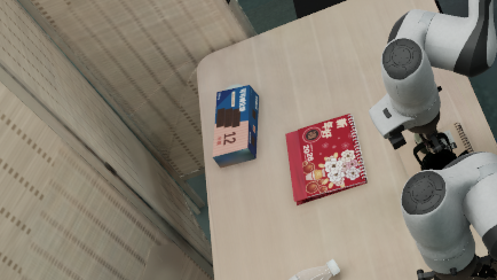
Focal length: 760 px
Let me know the depth of the red calendar.

5.9 ft

Can you tell whether the red calendar is broader than 0.3 ft?

yes

